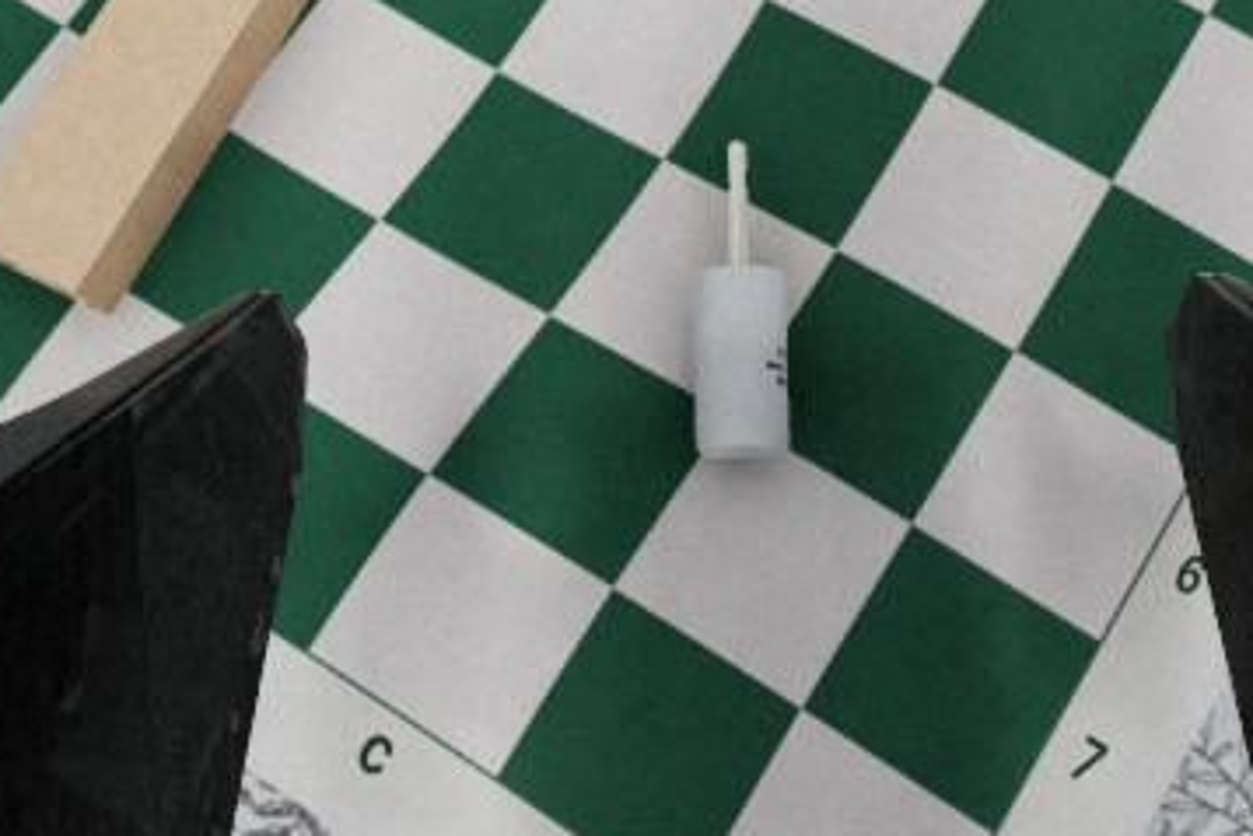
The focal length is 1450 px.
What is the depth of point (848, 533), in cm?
25.0
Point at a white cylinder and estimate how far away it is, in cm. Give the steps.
Pixel: (743, 344)
Endpoints: (740, 143), (740, 457)
Size in the image = 457 - 143 = 314 px
Actual size ≈ 5.6 cm
Distance from the camera = focal length * actual size / size in the image = 1450 * 5.6 / 314 = 25.9 cm
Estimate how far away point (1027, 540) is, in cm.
24.9
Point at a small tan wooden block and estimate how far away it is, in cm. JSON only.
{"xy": [152, 131], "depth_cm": 25.5}
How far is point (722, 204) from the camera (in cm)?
26.6
